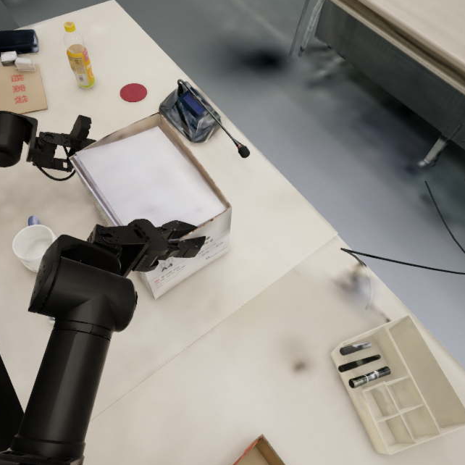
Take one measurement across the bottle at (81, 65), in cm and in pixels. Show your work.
Real size ≈ 18.3 cm
Edges: (70, 32), (88, 87)
Size in the image = √((88 − 70)² + (87 − 32)²) = 58 px
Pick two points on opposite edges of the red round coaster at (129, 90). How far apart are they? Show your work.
Real size ≈ 9.1 cm
Edges: (119, 92), (146, 92)
Size in the image = 146 − 119 = 27 px
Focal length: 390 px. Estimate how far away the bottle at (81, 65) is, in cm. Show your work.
Depth = focal length × real size / size in the image = 390 × 18.3 / 58 = 123.1 cm
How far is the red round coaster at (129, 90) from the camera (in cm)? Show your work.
Depth = focal length × real size / size in the image = 390 × 9.1 / 27 = 131.4 cm
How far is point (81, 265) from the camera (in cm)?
51.4
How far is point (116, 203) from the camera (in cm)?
81.9
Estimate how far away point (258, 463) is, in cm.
78.6
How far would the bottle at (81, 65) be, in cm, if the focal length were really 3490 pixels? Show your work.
Depth = focal length × real size / size in the image = 3490 × 18.3 / 58 = 1101.2 cm
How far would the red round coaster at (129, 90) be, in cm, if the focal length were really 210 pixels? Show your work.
Depth = focal length × real size / size in the image = 210 × 9.1 / 27 = 70.8 cm
